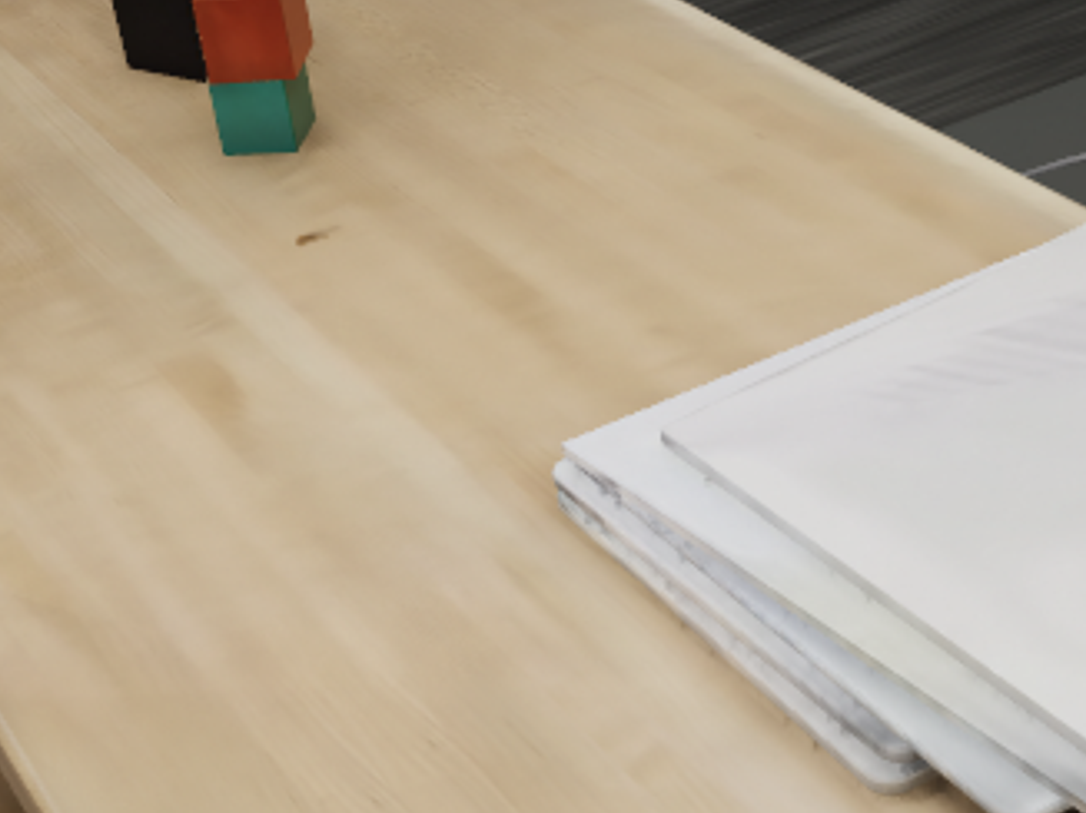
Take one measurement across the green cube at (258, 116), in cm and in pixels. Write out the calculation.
Actual size ≈ 5.8 cm
Endpoints: (216, 126), (312, 105)
Size in pixels = √((312 - 216)² + (126 - 105)²) = 98 px
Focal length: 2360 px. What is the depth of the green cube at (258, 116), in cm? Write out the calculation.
Distance = focal length · actual size / size in pixels = 2360 · 5.8 / 98 = 139.7 cm
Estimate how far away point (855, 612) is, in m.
0.872
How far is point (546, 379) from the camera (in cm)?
109.9
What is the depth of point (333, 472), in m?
1.056
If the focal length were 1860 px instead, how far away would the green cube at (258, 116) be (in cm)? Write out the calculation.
Distance = focal length · actual size / size in pixels = 1860 · 5.8 / 98 = 110.1 cm
